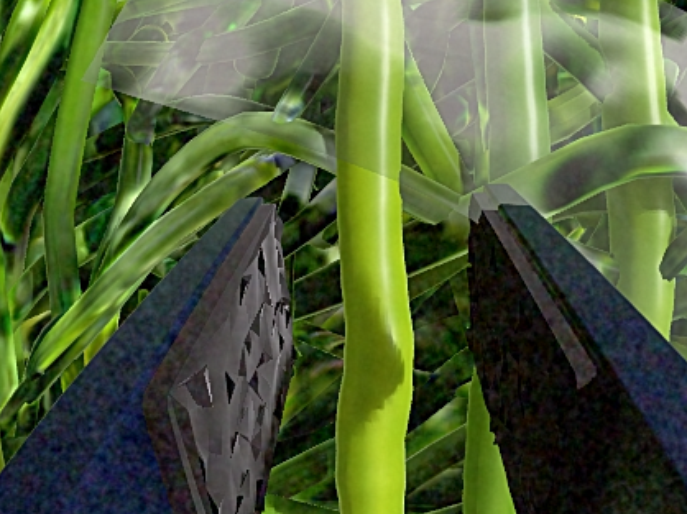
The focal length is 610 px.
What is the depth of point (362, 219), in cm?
10.9
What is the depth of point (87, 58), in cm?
12.1
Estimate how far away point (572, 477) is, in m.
0.042
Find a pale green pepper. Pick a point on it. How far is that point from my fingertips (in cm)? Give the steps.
Where the fingertips would meet: at (377, 278), depth ≈ 9.0 cm
Pale green pepper: at (383, 312), depth ≈ 11.0 cm
Ahead = object depth - fingertip depth = 11.0 - 9.0 = 2.0 cm
Right of the fingertips ≈ 0.0 cm
Down from the fingertips ≈ 0.6 cm
Distance = √(ahead² + right² + down²) = √(2.0² + 0.0² + 0.6²) = 2.1 cm
